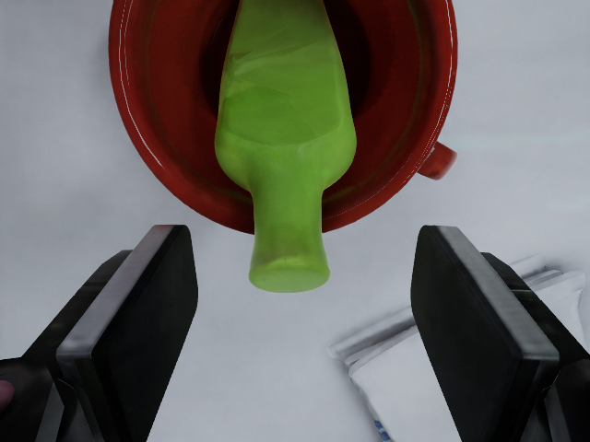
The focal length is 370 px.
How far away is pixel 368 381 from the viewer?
0.746 ft

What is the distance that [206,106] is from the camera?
0.165 m

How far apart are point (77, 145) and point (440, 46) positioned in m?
0.172

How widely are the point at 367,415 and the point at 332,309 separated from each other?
10.3cm

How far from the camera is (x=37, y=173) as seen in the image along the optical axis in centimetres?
18.9

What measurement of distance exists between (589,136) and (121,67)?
0.712ft

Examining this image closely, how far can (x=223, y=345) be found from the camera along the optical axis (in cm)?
24.0

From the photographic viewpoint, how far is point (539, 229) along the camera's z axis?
209 millimetres

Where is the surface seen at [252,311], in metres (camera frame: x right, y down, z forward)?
(-0.027, 0.057, 0.229)

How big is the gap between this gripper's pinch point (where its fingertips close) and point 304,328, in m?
0.164

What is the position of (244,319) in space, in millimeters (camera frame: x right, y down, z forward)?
(-32, 63, 232)

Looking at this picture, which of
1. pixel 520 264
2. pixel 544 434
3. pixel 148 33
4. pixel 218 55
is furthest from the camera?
pixel 520 264

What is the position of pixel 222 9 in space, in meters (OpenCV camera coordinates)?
(-0.031, -0.091, 0.157)

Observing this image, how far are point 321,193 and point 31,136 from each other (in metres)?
0.162

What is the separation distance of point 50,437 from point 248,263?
0.180 metres

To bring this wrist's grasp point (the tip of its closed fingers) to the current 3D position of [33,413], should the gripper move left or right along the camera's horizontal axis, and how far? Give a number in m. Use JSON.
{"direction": "left", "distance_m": 0.026}

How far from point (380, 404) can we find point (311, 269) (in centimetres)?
18.7

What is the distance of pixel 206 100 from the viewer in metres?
0.169

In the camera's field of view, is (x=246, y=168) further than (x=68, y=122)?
No

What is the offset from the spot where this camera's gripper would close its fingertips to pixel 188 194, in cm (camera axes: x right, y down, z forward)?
(-3.3, -1.7, 2.6)

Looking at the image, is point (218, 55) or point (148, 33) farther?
point (218, 55)

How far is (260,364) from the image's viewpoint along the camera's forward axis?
0.248 m

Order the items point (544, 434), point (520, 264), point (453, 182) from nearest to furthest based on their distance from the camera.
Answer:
point (544, 434) → point (453, 182) → point (520, 264)

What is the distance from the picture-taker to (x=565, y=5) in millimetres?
163

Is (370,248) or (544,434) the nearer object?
(544,434)

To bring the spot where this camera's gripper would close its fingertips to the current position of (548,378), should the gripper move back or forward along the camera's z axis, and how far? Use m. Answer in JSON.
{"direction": "back", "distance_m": 0.039}

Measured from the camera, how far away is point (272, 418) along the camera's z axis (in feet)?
0.887
